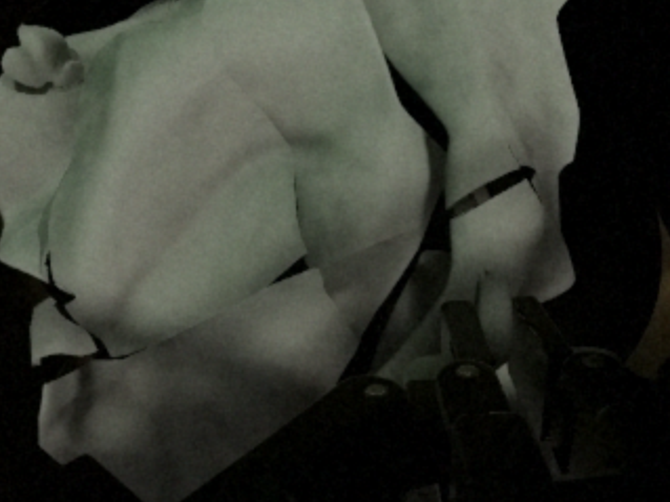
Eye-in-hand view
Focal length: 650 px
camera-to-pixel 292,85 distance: 9.6 in
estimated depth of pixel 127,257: 9.0 in
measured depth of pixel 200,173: 9.7 in
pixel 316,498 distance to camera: 3.9 in
